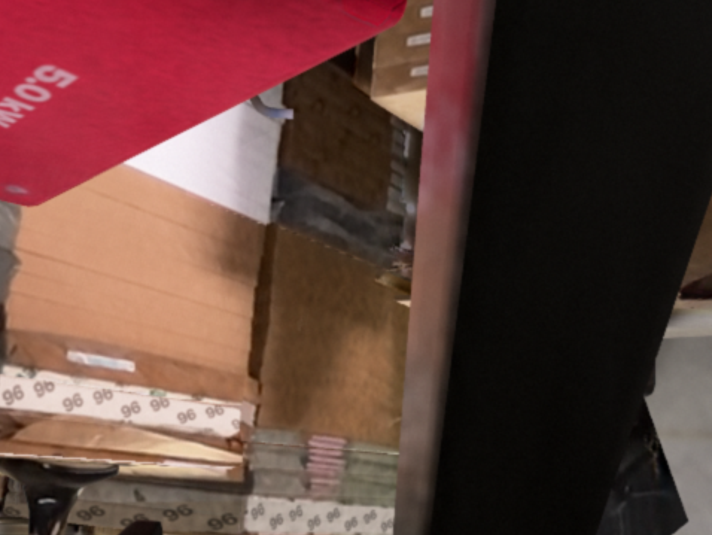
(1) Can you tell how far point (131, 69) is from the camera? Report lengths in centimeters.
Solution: 45.7 centimeters.
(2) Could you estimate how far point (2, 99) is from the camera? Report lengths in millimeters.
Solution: 511 millimeters.
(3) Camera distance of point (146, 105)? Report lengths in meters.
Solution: 0.500 meters.
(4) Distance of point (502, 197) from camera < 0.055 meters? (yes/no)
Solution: Yes.
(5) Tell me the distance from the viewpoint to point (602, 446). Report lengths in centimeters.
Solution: 3.6 centimeters.
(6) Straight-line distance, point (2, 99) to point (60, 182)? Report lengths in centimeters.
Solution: 14.7 centimeters.
